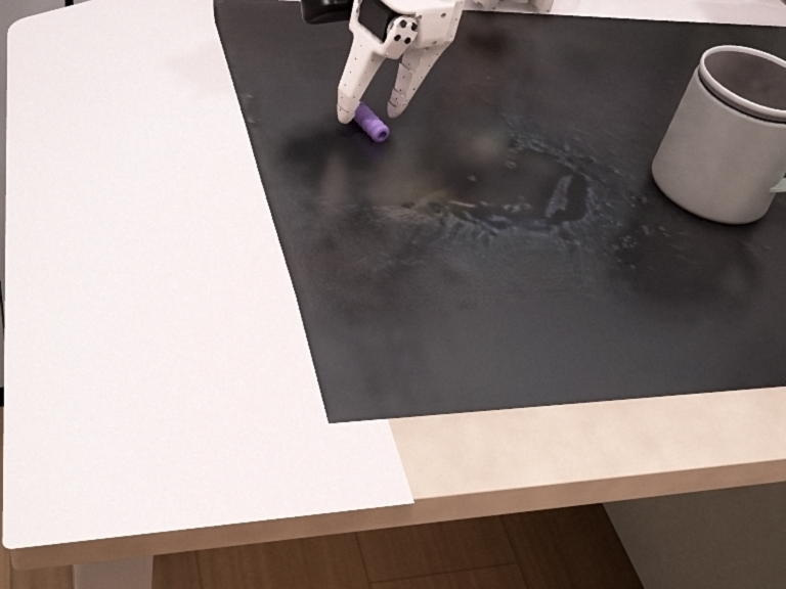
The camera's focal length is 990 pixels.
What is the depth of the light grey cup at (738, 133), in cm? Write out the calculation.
Physical size: about 13.0 cm
Opposite edges: (700, 216), (775, 56)
Size in the image = sqrt((775 - 700)^2 + (216 - 56)^2) = 177 px
Distance = focal length * physical size / size in the image = 990 * 13.0 / 177 = 72.7 cm
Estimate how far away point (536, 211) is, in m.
0.698
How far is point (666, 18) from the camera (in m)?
0.974
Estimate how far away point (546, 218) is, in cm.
69.4
